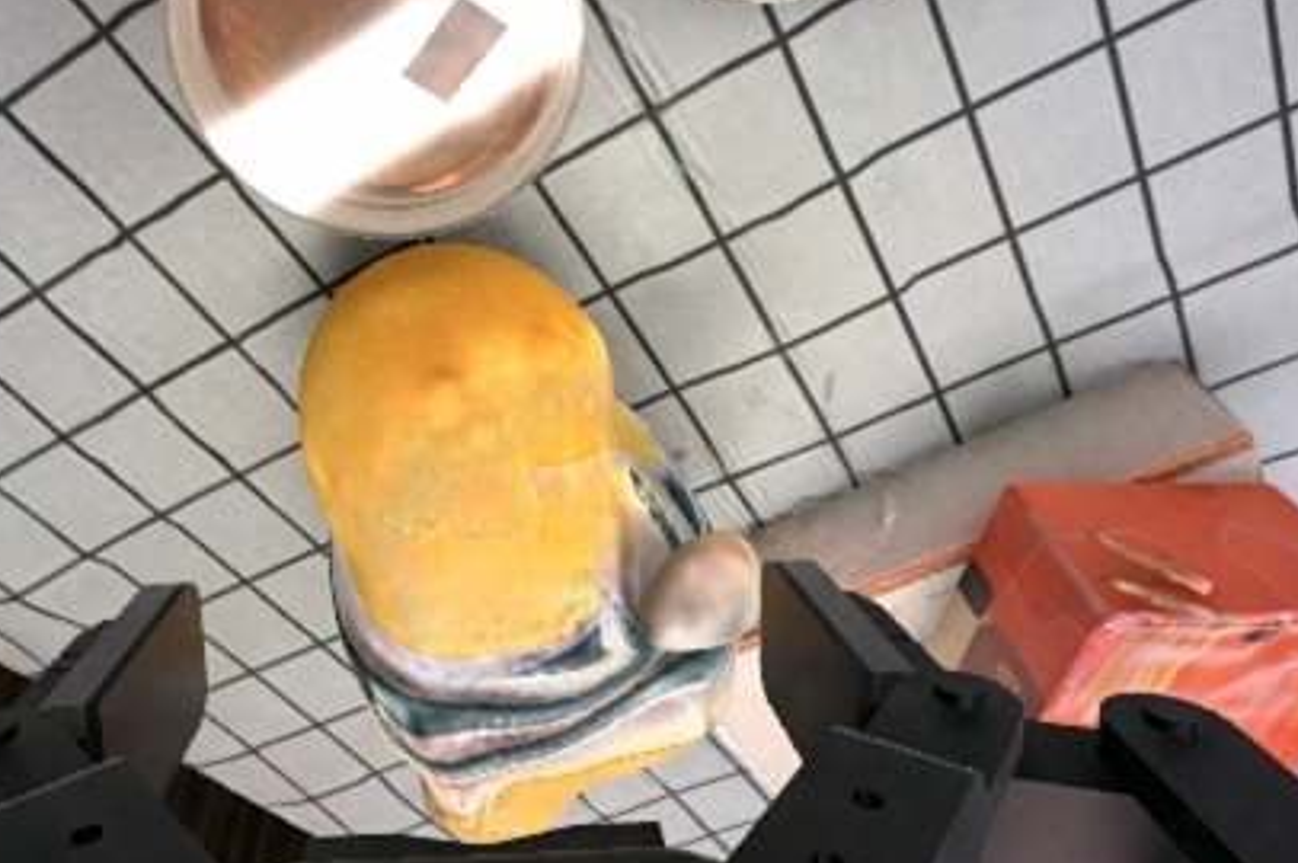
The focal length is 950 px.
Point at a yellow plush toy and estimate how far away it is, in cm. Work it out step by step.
Pixel: (468, 637)
Endpoints: (347, 285), (643, 766)
Size in the image = sqrt((643 - 347)^2 + (766 - 285)^2) = 565 px
Real size ≈ 15.0 cm
Distance = focal length * real size / size in the image = 950 * 15.0 / 565 = 25.2 cm
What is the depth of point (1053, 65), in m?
0.259
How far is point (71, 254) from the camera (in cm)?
28.9
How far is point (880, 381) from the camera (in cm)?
31.8
